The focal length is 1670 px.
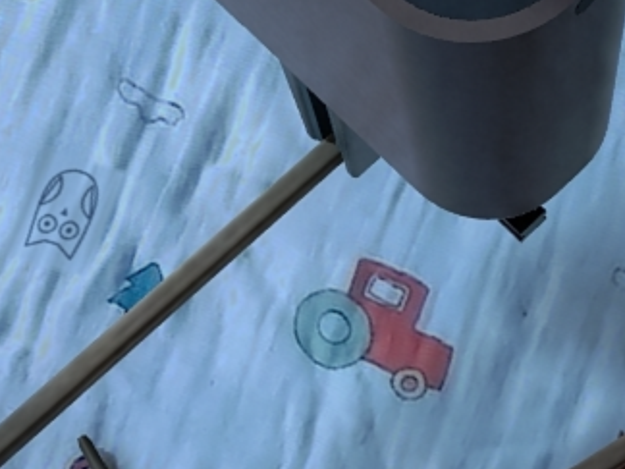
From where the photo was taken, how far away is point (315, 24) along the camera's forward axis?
0.954ft

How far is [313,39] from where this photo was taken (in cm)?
30.1

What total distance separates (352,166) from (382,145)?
98 mm

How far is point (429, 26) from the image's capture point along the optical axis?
24.9 cm

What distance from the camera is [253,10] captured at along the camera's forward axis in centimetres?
32.4

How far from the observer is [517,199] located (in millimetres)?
313

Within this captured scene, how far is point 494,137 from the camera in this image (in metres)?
0.282

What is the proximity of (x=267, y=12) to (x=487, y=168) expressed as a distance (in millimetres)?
53

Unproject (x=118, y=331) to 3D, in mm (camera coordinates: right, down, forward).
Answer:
(-47, 24, 410)

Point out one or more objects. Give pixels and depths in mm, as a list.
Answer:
- wooden chopstick [280,197]: 419 mm

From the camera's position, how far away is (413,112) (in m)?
0.283

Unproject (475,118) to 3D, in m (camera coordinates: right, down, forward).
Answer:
(0.027, -0.019, 0.275)

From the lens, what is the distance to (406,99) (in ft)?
0.916
